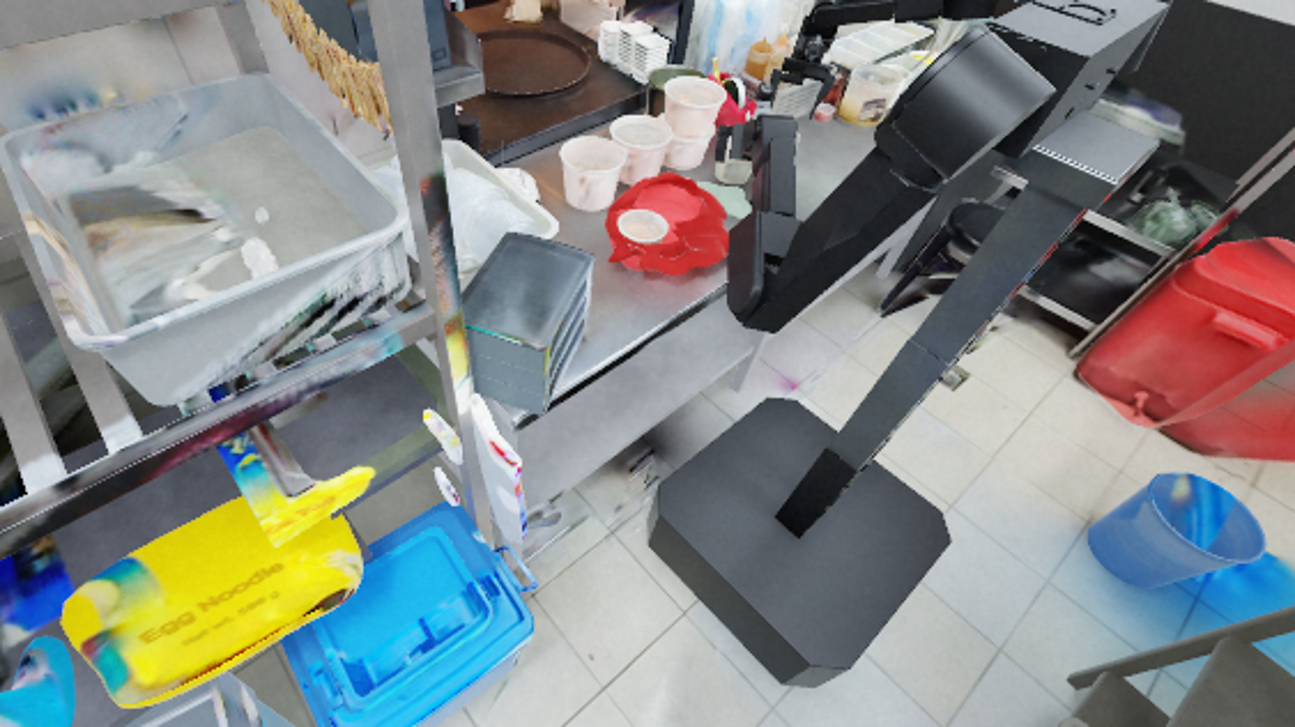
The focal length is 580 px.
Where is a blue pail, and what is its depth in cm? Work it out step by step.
Location: (1137, 548)
Edge pixels: (1159, 474), (1186, 577)
Size in pixels = √((1186 - 1159)² + (577 - 474)²) = 106 px
Actual size ≈ 28.2 cm
Depth = focal length × actual size / size in pixels = 580 × 28.2 / 106 = 154.3 cm
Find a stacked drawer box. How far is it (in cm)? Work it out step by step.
Location: (550, 288)
Edge pixels: (495, 399), (548, 239)
Size in pixels = √((548 - 495)² + (399 - 239)²) = 169 px
Actual size ≈ 27.9 cm
Depth = focal length × actual size / size in pixels = 580 × 27.9 / 169 = 95.8 cm
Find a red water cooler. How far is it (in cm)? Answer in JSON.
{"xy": [1199, 341], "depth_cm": 182.1}
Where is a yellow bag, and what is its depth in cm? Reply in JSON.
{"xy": [175, 626], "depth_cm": 86.5}
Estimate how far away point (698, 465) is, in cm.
162.4
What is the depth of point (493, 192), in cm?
109.9
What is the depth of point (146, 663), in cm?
83.6
